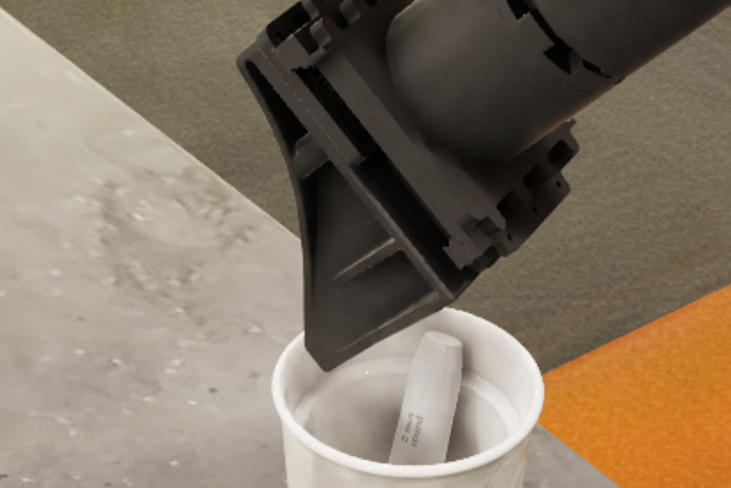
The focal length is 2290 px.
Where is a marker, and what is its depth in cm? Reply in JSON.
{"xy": [427, 434], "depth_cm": 79.8}
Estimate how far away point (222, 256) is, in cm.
108.4
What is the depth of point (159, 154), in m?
1.156
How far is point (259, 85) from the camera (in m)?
0.701
